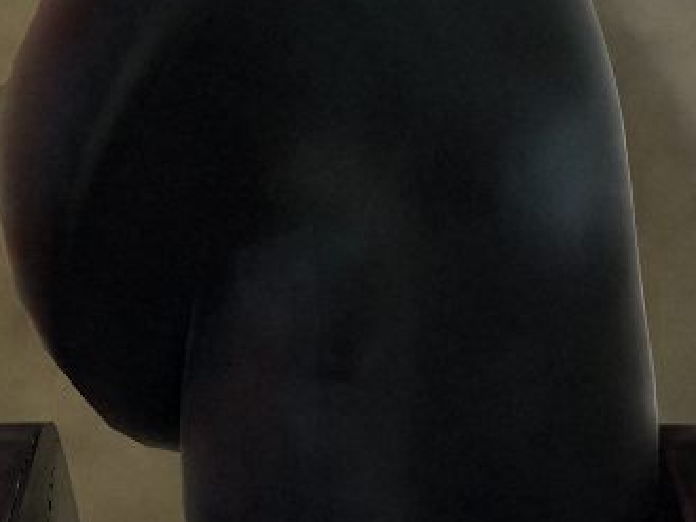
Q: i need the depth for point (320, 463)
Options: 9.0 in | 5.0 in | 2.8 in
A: 2.8 in
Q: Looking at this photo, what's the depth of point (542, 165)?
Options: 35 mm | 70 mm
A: 70 mm
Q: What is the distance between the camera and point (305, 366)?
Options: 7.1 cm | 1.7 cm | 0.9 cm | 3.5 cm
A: 7.1 cm
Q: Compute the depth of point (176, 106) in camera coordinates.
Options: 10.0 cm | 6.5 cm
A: 6.5 cm
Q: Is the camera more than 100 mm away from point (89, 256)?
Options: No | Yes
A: No
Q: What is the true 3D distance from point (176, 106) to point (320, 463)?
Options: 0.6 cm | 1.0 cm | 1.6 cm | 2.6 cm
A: 2.6 cm
